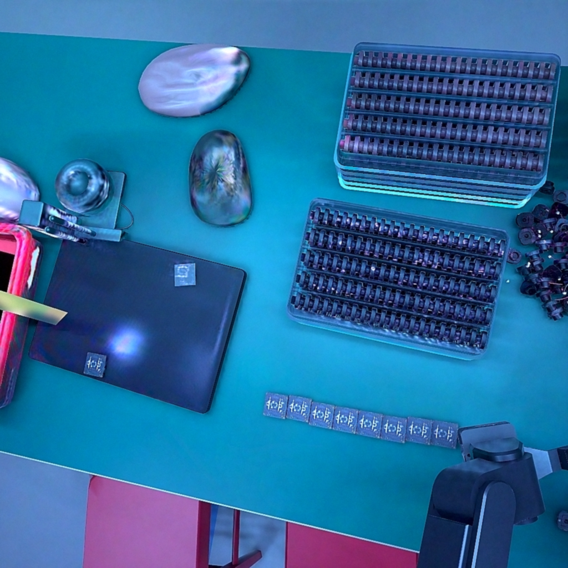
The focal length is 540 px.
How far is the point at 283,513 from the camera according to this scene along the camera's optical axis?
87.5 cm

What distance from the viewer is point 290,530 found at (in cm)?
116.0

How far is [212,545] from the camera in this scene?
1.63m

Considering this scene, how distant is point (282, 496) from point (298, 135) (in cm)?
61.4

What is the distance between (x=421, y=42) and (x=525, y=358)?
4.064ft

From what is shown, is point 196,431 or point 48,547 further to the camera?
point 48,547

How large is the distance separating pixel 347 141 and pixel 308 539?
2.741 feet

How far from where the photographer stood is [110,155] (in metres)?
1.01

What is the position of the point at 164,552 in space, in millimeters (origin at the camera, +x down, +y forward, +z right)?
(600, 1202, -267)

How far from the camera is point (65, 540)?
1.72 m

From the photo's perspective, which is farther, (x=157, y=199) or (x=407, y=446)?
(x=157, y=199)

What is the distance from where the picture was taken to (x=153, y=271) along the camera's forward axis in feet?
3.12

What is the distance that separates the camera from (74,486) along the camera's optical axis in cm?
173.2

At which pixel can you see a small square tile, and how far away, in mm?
[181,272], 937 mm

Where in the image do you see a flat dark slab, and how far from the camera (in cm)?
(121, 305), 95.3 cm

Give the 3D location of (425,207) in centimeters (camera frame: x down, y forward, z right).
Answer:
(-12.8, 89.6, 23.6)

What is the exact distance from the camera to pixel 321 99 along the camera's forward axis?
95.3 centimetres

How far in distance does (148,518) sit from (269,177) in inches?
32.10

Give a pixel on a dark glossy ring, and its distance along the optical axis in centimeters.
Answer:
(91, 186), 94.6 centimeters

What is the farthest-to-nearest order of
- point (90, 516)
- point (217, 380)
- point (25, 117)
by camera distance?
point (90, 516), point (25, 117), point (217, 380)
